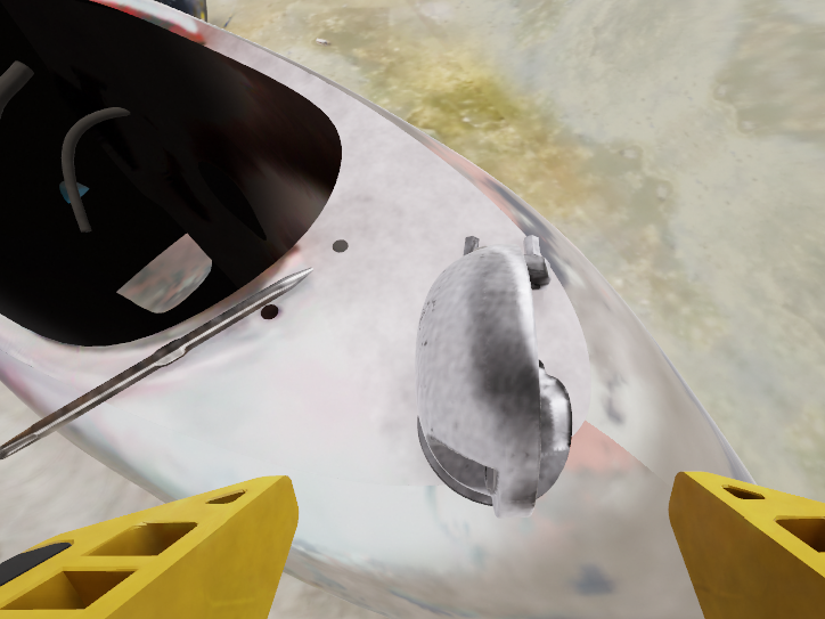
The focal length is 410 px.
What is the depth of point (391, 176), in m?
0.239
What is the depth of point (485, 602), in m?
0.178
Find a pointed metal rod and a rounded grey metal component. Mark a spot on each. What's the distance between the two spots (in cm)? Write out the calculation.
Pointed metal rod: pixel (215, 324), depth ~ 18.9 cm
Rounded grey metal component: pixel (465, 347), depth ~ 13.1 cm
Gap across the image ~ 11.5 cm
Depth gap = 18.9 - 13.1 = 5.8 cm
Straight-line distance = sqrt(gap across the image**2 + depth gap**2) = sqrt(11.5**2 + 5.8**2) = 12.9 cm
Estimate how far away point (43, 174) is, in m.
0.446
